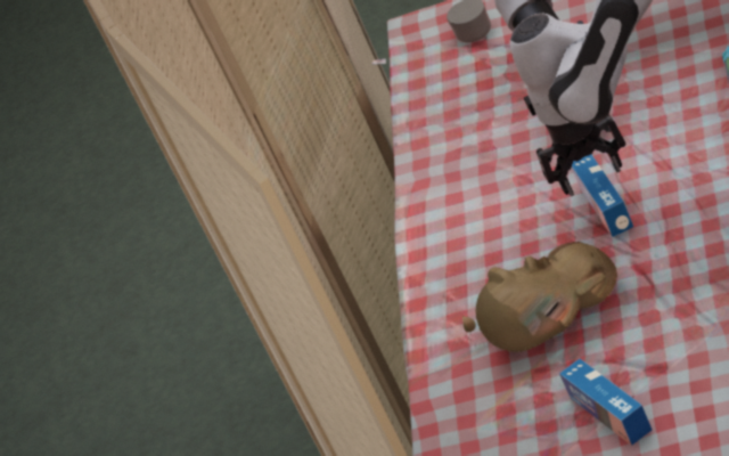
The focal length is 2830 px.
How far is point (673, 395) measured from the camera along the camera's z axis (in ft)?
14.27

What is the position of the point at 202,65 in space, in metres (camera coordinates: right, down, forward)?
(-0.273, -0.273, 4.764)

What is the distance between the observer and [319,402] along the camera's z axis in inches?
162.18

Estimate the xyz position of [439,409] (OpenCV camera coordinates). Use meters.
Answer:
(0.119, 0.290, 4.519)

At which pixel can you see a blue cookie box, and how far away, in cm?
(587, 389), 434.1 cm

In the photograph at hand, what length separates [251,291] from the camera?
4.08m

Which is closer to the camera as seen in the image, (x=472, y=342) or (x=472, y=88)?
(x=472, y=342)

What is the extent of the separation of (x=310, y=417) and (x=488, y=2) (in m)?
1.33

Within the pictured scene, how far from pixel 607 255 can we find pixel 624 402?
0.43m

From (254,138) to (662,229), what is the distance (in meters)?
0.77

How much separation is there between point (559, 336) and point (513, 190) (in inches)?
16.19

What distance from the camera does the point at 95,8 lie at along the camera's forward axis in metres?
3.87

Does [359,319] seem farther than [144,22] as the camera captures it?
Yes

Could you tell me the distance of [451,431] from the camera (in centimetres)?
446.9

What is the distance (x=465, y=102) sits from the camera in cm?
512.3

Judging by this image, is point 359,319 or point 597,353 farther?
point 359,319

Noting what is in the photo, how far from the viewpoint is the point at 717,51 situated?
4964 mm

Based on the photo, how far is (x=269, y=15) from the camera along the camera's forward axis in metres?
5.06
